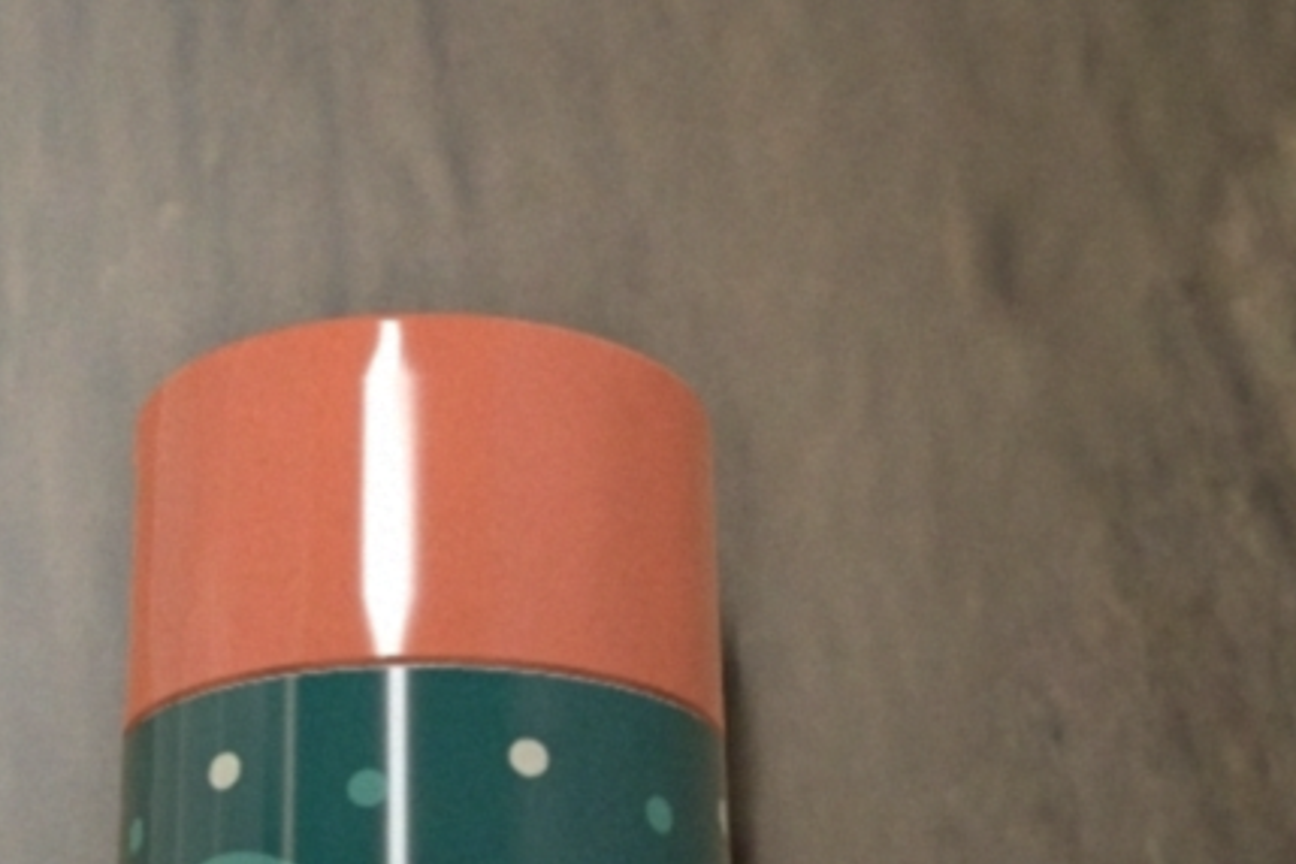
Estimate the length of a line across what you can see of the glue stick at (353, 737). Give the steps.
True size ≈ 2.6 cm
Edge pixels: (123, 737), (725, 737)
Apparent size = 725 − 123 = 602 px
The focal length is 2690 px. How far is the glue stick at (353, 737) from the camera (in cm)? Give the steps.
Distance from the camera = focal length × true size / apparent size = 2690 × 2.6 / 602 = 11.6 cm
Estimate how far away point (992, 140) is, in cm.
14.6
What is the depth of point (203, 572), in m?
0.113
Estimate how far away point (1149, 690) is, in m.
0.135
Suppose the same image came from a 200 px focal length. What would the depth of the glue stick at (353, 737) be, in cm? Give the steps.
Distance from the camera = focal length × true size / apparent size = 200 × 2.6 / 602 = 0.9 cm
